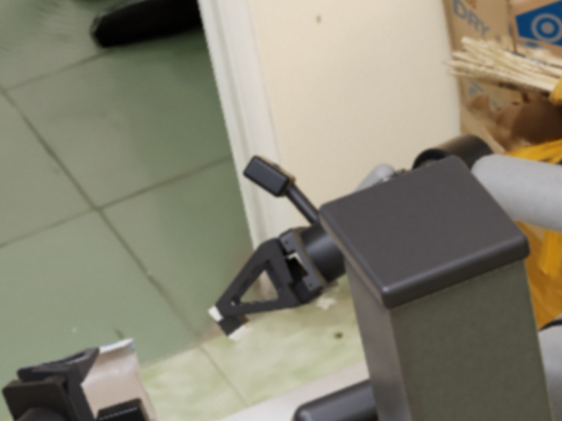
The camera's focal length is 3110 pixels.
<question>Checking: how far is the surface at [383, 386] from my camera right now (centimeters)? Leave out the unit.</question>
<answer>219</answer>
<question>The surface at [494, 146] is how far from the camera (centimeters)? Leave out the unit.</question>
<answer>373</answer>
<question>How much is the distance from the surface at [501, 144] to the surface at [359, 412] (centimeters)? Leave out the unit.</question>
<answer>152</answer>
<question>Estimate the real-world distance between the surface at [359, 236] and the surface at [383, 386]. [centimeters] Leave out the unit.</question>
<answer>12</answer>
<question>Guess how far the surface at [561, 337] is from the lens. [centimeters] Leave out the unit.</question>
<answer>243</answer>
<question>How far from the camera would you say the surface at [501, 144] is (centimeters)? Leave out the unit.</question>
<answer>384</answer>
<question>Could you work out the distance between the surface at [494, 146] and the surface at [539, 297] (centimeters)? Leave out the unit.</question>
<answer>19</answer>
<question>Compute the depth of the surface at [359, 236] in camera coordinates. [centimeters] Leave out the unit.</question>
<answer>213</answer>
